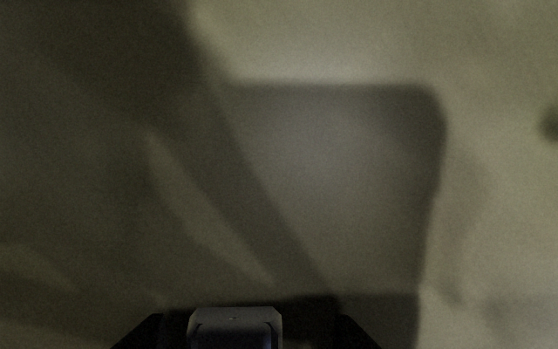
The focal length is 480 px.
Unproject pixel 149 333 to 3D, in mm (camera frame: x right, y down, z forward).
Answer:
(-26, 32, 95)

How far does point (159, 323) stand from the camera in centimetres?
10.3

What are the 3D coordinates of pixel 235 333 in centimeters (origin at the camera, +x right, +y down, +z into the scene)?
(-0.9, 3.4, 10.1)

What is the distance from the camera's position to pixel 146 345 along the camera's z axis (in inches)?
3.61

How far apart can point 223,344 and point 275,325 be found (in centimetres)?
1.2

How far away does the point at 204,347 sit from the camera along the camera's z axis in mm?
102

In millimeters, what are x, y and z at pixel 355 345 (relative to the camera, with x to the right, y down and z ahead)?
(14, 32, 90)

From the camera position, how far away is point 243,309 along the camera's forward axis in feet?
0.352

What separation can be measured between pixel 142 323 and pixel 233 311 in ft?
0.064

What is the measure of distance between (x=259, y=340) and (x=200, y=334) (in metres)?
0.012

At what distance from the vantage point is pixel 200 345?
0.336ft

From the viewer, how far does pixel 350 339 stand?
93 mm

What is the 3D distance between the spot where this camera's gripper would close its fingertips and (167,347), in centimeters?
2.0

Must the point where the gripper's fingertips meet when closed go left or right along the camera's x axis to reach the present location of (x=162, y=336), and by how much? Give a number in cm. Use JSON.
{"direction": "left", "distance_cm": 1.9}

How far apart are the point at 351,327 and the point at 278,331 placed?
16 mm

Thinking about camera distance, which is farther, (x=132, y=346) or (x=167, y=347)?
(x=167, y=347)

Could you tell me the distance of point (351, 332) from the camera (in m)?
0.097

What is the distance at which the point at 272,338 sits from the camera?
0.104 metres

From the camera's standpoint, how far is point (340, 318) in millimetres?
105

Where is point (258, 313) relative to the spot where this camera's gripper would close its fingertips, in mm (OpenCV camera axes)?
(2, -7, -6)
